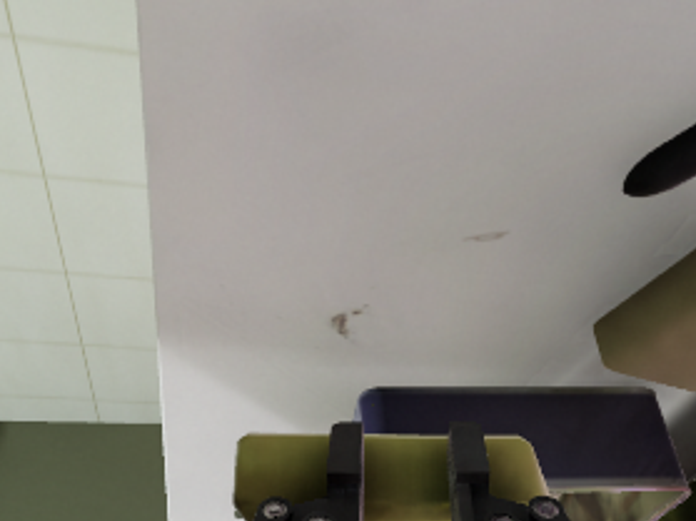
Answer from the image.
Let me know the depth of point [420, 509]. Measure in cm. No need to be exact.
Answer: Depth: 17 cm.
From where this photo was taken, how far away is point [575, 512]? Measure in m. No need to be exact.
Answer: It's about 0.42 m away.
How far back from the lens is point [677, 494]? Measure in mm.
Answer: The camera is 312 mm from point [677, 494].
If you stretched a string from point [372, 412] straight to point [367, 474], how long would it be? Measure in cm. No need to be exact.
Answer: Just about 13 cm.
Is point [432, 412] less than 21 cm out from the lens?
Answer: No.
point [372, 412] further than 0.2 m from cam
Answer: Yes.
